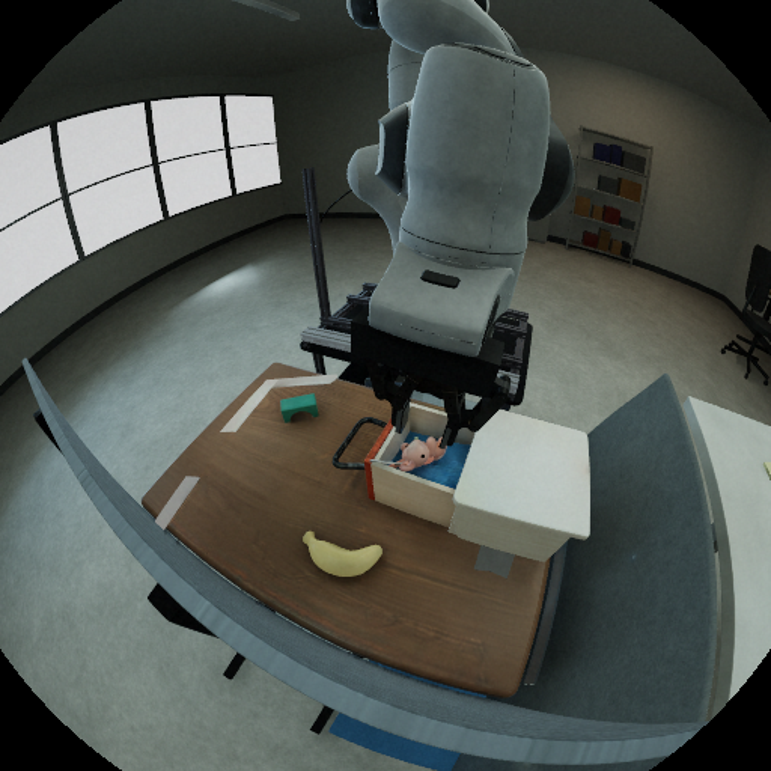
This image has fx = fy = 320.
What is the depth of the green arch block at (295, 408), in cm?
52.8
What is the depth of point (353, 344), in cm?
19.9
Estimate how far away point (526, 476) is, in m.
0.315
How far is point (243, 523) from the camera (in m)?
0.382
